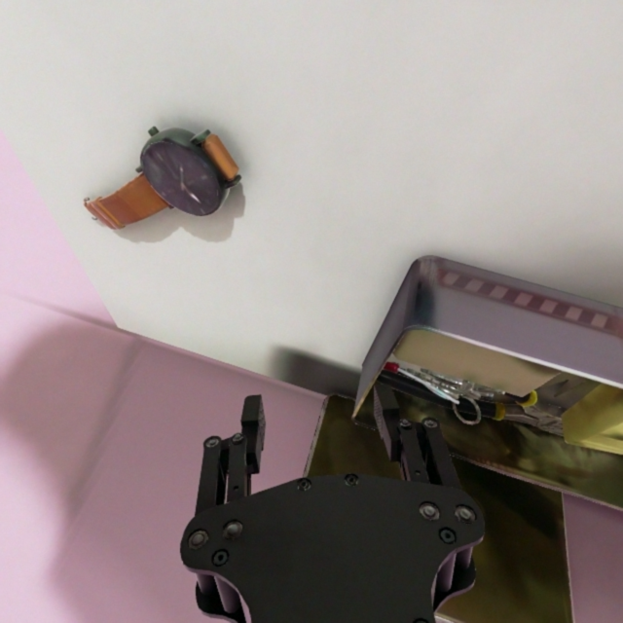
Q1. How much further away from here is the spot at <530, 531> than the spot at <591, 425>, in meters?
A1. 0.084

Q2. How far does the brown strap watch seen at <179, 172> lie from the point of view of this shot, in meters?
A2. 0.165

Q3. From where this photo was taken, how far away is the spot at <431, 354>, in meters?
A3. 0.207

Q4. Along the optical axis, what's the offset from the spot at <394, 408> to the spot at <415, 384>, in meters?
A4. 0.117

Q5. Estimate the camera's range to the spot at <396, 428>. (in meters)
A5. 0.148

Q6. Distance of the spot at <617, 307> from the lens, in meters?
A6. 0.174

